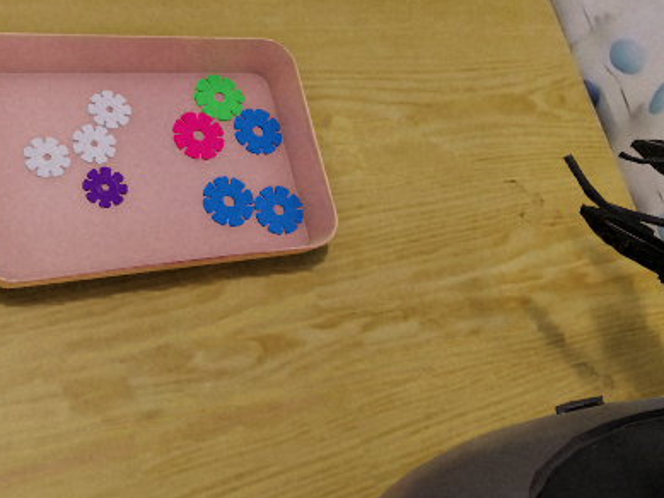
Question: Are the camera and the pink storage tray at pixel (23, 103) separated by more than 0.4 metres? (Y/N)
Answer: Y

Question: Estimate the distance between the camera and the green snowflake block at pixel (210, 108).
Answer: 0.666 metres.

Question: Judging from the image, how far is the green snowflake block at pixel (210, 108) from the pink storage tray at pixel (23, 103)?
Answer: Roughly 0.143 metres.

